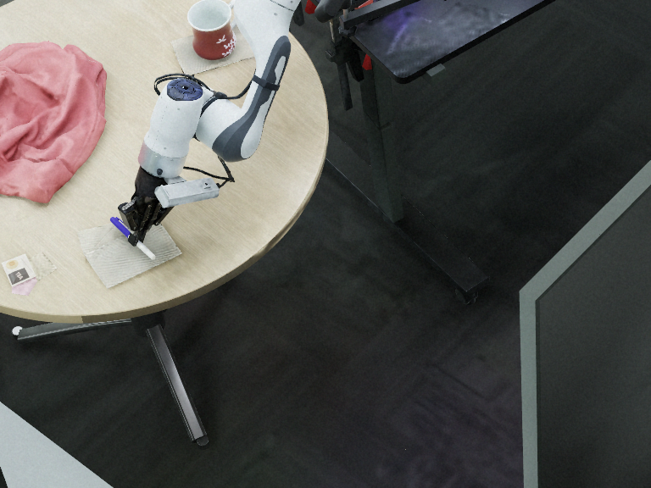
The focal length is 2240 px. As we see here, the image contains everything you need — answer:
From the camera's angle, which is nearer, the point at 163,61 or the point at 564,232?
the point at 163,61

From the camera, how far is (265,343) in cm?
512.3

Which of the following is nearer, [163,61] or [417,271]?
[163,61]

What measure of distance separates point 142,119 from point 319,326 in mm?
781

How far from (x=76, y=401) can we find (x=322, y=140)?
95.5 centimetres

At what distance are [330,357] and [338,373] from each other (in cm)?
5.0

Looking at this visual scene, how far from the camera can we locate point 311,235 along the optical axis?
5308mm

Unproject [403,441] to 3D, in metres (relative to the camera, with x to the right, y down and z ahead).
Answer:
(0.172, 0.434, 4.926)

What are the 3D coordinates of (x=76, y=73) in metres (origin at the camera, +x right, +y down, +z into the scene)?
(-0.509, -0.350, 4.593)

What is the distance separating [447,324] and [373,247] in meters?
0.29

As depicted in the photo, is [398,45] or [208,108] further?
[398,45]

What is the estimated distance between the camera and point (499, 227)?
5277mm

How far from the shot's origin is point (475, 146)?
543.8 cm

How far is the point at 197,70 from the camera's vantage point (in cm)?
467.8

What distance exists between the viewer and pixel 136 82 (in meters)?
4.68

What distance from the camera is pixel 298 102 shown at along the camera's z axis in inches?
181.20

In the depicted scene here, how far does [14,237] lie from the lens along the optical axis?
444.2 centimetres

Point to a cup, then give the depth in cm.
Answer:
(210,16), 469.7 cm
